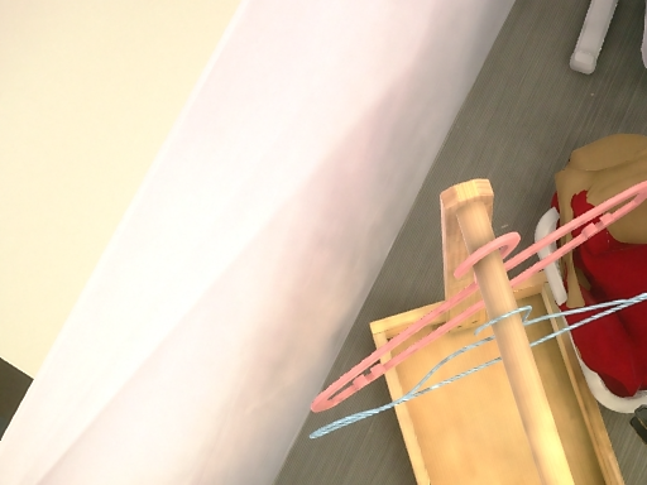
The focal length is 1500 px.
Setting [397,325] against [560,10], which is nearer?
[397,325]

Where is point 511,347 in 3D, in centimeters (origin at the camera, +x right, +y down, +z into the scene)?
(16.7, 9.4, 133.8)

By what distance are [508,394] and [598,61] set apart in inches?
18.47

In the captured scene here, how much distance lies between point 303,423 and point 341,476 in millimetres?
83

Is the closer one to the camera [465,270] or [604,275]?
[465,270]

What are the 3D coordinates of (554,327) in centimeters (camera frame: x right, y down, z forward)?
(29.3, 10.8, 190.8)

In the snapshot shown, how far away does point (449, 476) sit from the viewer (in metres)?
1.882

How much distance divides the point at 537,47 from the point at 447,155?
0.195 m

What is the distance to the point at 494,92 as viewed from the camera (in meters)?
2.015

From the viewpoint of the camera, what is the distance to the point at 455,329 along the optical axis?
1.910 metres

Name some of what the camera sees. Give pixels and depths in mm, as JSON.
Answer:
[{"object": "white basket", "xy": [608, 399], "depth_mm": 1787}, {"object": "thick pink hanger", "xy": [380, 369], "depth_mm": 1542}, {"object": "blue wire hanger", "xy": [411, 393], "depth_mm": 1455}]

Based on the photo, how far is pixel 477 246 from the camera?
4.480 ft

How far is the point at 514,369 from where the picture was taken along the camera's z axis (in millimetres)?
1333

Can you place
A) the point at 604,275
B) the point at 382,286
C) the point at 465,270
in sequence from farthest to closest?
the point at 382,286 → the point at 604,275 → the point at 465,270

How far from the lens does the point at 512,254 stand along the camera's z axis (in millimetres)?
1953

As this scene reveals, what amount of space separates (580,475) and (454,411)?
0.576ft

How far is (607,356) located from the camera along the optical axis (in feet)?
5.858

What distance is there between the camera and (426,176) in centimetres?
199.2
